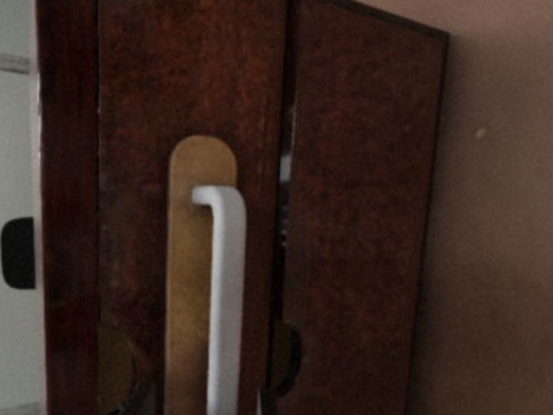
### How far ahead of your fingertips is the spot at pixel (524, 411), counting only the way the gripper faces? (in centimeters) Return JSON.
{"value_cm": 4.0}

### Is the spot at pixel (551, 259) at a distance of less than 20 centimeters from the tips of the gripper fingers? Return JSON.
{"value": true}

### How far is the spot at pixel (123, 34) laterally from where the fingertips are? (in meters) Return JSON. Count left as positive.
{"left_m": 0.031}

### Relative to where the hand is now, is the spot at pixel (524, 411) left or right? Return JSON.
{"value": "right"}

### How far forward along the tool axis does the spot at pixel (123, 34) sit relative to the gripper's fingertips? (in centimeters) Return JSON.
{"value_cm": 0.9}

